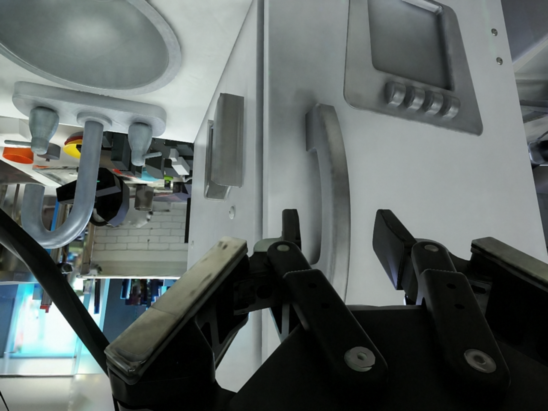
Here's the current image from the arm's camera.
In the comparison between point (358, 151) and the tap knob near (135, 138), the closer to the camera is point (358, 151).
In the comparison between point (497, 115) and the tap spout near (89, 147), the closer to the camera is point (497, 115).
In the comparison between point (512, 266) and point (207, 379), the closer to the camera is point (207, 379).
